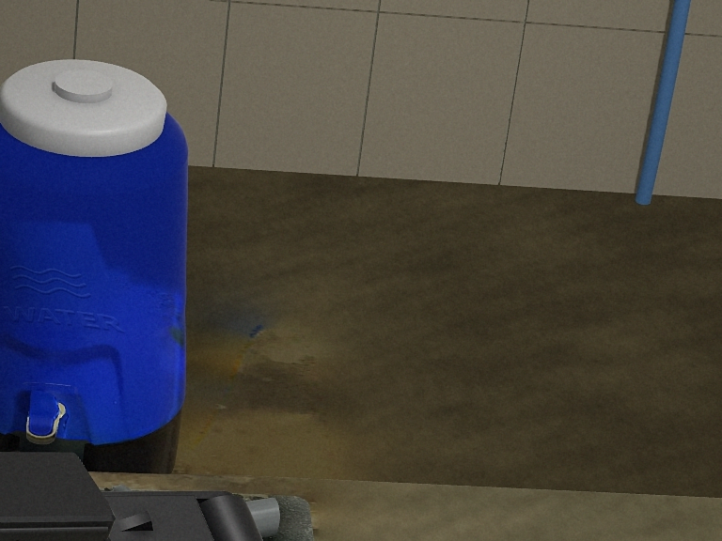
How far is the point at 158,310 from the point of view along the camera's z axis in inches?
108.39

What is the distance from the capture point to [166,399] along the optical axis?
2.820m

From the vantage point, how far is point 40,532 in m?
1.813

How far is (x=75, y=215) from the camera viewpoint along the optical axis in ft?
8.691

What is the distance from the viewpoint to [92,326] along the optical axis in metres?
2.710

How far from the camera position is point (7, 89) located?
106.09 inches

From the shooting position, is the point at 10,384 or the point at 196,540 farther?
the point at 10,384

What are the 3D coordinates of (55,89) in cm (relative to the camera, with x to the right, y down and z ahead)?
(-31.6, -18.8, 269.5)

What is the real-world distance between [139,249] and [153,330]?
4.16 inches

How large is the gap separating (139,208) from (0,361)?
0.235 metres

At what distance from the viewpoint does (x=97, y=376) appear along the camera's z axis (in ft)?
9.011

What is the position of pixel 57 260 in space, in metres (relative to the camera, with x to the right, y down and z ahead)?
(-0.312, -0.010, 2.672)

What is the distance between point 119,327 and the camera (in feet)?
8.935

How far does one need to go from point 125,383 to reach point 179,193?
212mm

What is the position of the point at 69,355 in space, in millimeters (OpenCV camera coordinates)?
(-306, 89, 2727)

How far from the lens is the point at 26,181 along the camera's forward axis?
2642 mm

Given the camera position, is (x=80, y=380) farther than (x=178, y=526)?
Yes

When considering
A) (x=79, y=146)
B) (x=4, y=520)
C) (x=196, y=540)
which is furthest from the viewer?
(x=79, y=146)

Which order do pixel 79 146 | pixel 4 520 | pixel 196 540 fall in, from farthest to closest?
1. pixel 79 146
2. pixel 196 540
3. pixel 4 520

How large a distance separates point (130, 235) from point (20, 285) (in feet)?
0.418

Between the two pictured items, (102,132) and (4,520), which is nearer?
(4,520)

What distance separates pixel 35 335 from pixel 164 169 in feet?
0.729
